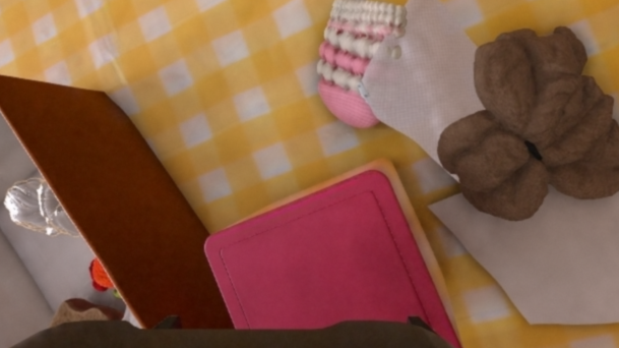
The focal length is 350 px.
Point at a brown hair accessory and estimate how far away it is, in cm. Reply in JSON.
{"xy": [530, 97], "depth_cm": 21.7}
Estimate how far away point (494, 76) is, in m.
0.216
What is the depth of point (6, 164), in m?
0.332
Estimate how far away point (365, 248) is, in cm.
18.3
